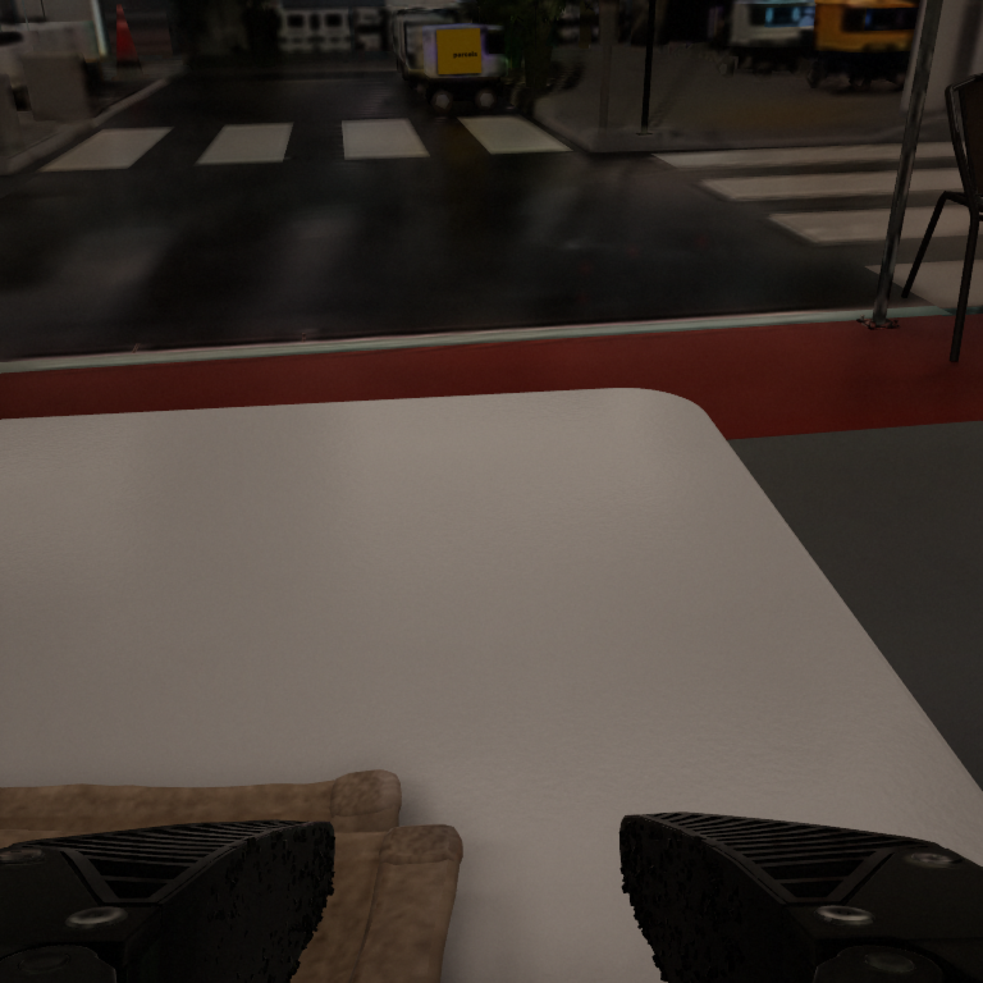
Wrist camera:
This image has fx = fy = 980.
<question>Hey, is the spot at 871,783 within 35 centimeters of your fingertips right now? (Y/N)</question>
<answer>Y</answer>
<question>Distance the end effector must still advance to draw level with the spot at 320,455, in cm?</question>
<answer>27.4</answer>
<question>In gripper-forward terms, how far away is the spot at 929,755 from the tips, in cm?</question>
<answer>10.8</answer>
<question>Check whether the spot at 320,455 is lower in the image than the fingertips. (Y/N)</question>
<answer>N</answer>
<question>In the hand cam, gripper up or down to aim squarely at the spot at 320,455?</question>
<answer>up</answer>
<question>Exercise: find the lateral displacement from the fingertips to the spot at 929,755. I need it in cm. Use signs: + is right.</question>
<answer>12.2</answer>
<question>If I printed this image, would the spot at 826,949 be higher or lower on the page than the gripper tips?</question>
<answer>lower</answer>
